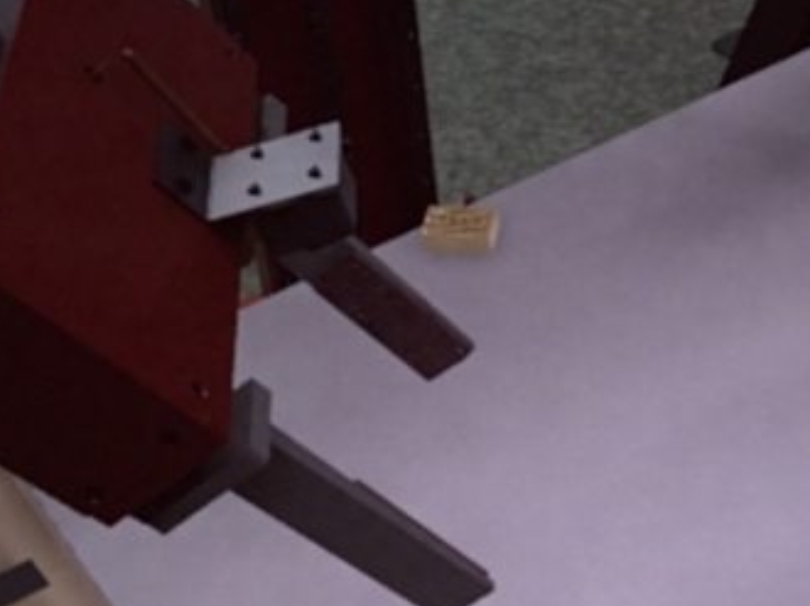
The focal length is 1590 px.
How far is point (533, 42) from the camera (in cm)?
214.5
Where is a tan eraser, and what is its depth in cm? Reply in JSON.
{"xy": [443, 231], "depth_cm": 74.5}
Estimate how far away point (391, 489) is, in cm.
64.5
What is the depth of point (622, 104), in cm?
203.0
